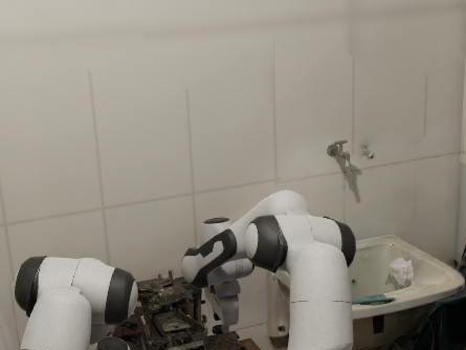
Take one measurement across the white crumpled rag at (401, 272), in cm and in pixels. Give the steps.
Actual size ≈ 10.9 cm
Endpoints: (401, 257), (401, 286)
Size in pixels = 286 - 257 = 29 px
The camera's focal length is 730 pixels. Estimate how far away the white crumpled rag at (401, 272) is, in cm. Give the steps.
Depth = focal length × actual size / size in pixels = 730 × 10.9 / 29 = 274.4 cm
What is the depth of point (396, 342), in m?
3.006
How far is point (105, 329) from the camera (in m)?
1.439
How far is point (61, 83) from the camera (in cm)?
235.2
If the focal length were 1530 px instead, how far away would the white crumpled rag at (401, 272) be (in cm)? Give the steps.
Depth = focal length × actual size / size in pixels = 1530 × 10.9 / 29 = 575.1 cm
